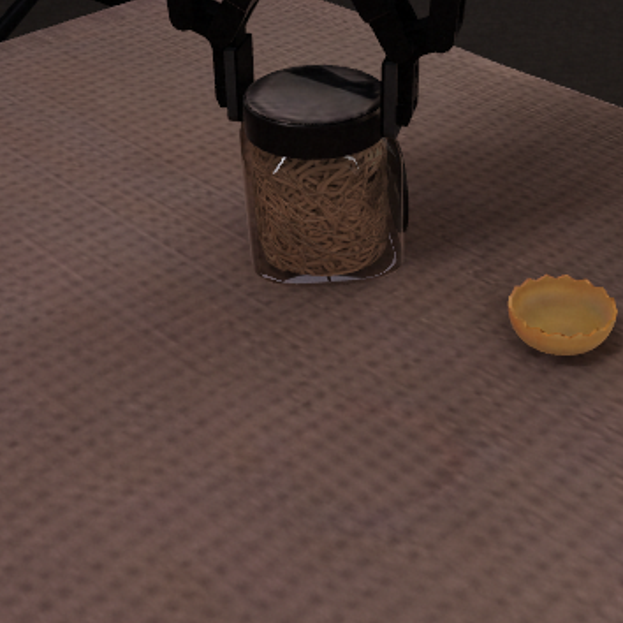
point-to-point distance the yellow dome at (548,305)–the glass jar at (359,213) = 98 millimetres
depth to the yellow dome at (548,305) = 548 millimetres
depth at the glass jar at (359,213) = 544 millimetres
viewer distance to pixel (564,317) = 544 millimetres
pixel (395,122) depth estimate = 531 millimetres
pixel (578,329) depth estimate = 537 millimetres
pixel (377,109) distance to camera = 530 millimetres
